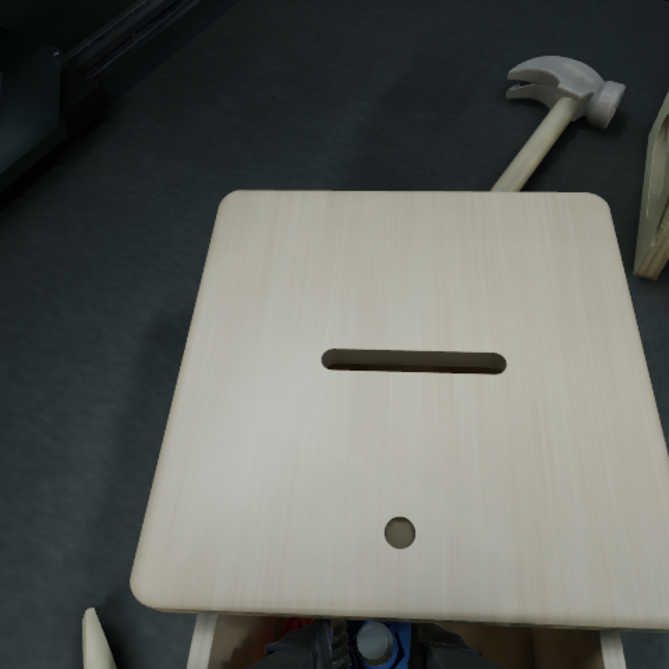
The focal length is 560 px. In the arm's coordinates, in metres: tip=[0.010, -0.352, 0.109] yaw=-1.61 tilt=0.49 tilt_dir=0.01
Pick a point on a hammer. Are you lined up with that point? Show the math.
Hammer: pixel (566, 102)
Where the gripper would land: (373, 639)
Gap right in the image ~ 0.131 m
Gap up in the image ~ 0.316 m
Image right, in the arm's axes = (cos(yaw), sin(yaw)) = (cos(-1.61), sin(-1.61)) = (-0.039, -0.999)
Image up, in the arm's axes = (-sin(yaw), cos(yaw)) = (0.999, -0.039)
Move = gap right * image right + gap up * image up = 0.131 * (-0.039, -0.999) + 0.316 * (0.999, -0.039) = (0.311, -0.143) m
New position = tip + move = (0.010, -0.352) + (0.311, -0.143) = (0.321, -0.495) m
Distance to move = sqrt(0.311**2 + (-0.143)**2) = 0.342 m
Lined up (within 0.02 m)? 0.342 >= 0.02, so no
